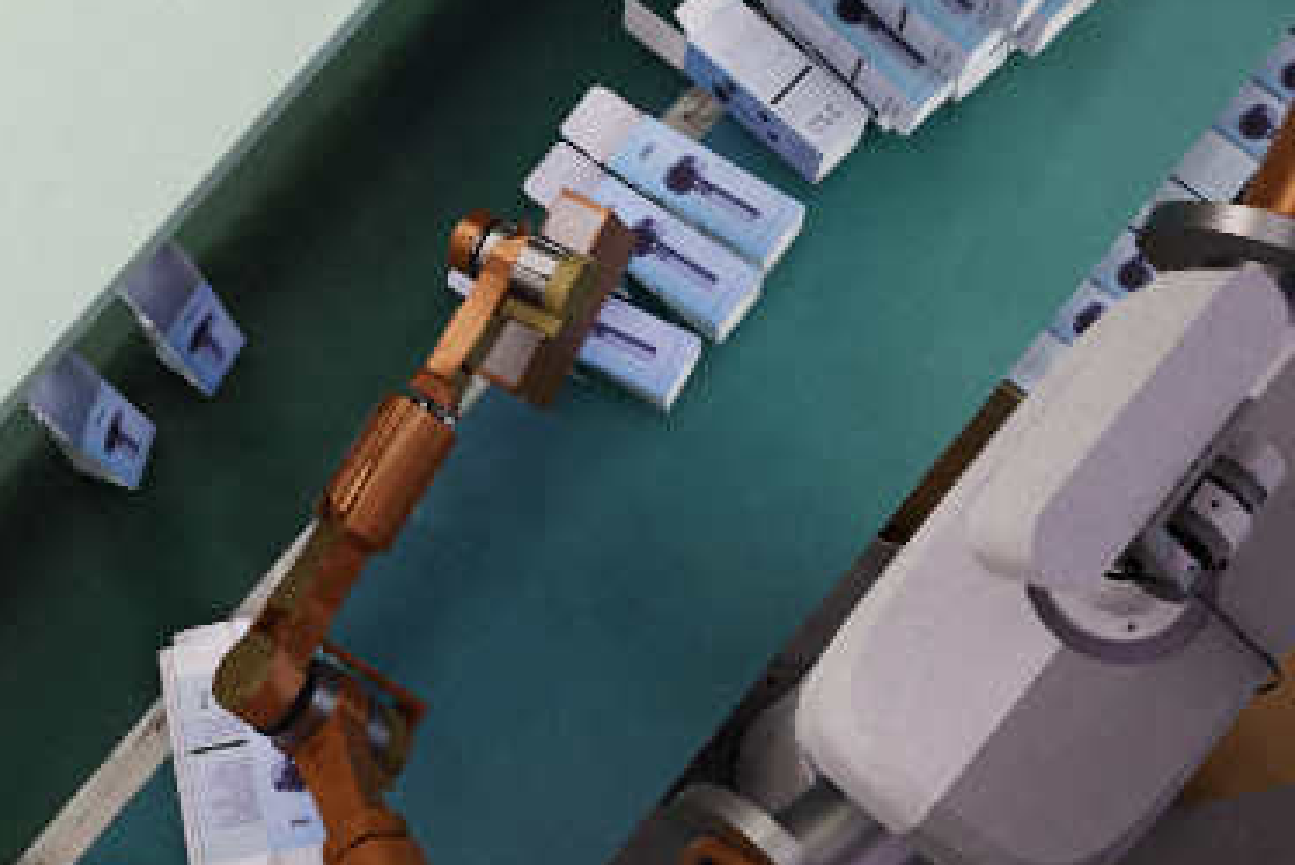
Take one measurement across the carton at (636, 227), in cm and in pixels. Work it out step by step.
Real span ≈ 23.0 cm
Opposite edges: (546, 156), (742, 312)
Span in the image = √((742 − 546)² + (312 − 156)²) = 251 px
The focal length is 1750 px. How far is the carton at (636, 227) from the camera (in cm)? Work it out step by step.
Depth = focal length × real span / span in the image = 1750 × 23.0 / 251 = 160.4 cm
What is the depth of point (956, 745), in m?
0.828
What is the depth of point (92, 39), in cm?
104.2
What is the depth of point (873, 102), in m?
1.477
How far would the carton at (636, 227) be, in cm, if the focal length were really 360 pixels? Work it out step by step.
Depth = focal length × real span / span in the image = 360 × 23.0 / 251 = 33.0 cm
